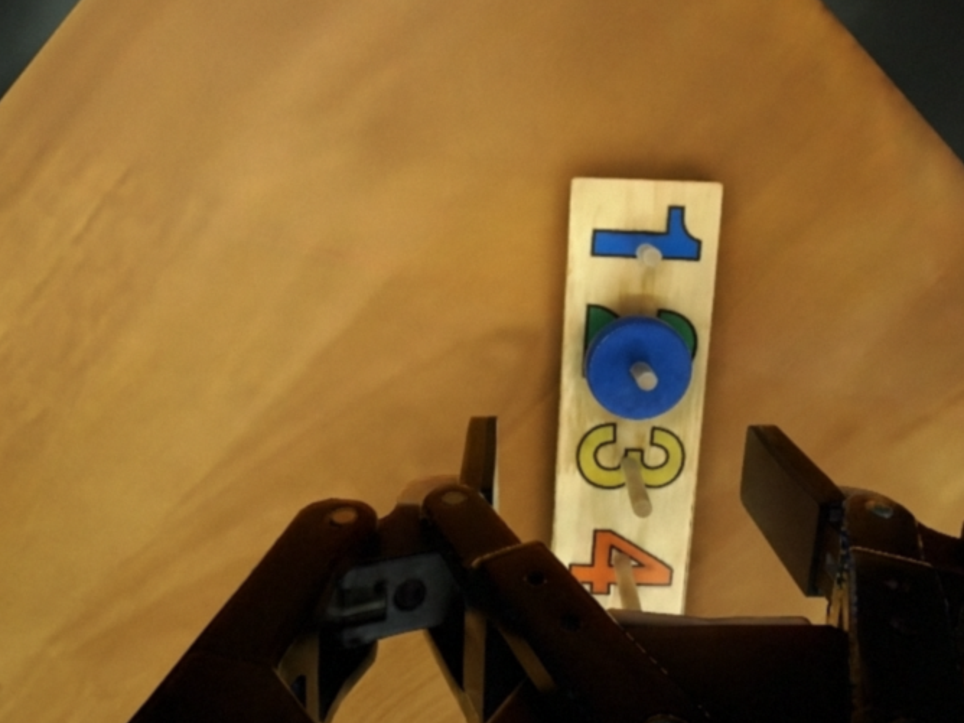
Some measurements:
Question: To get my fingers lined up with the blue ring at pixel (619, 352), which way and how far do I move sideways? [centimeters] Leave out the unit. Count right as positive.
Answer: 1.1

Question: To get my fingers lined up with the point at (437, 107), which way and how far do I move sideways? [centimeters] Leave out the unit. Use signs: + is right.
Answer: -5.3

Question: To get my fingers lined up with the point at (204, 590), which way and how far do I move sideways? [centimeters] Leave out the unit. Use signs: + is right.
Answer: -15.6

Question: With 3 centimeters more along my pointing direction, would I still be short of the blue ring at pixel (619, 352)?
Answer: yep

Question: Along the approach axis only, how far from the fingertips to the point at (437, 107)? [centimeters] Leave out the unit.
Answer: 8.5

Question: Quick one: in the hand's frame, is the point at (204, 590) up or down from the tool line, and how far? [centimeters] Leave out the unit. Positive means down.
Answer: 10.3

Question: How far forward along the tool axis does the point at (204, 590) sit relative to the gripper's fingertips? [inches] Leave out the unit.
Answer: 3.3

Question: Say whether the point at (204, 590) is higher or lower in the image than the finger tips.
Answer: lower

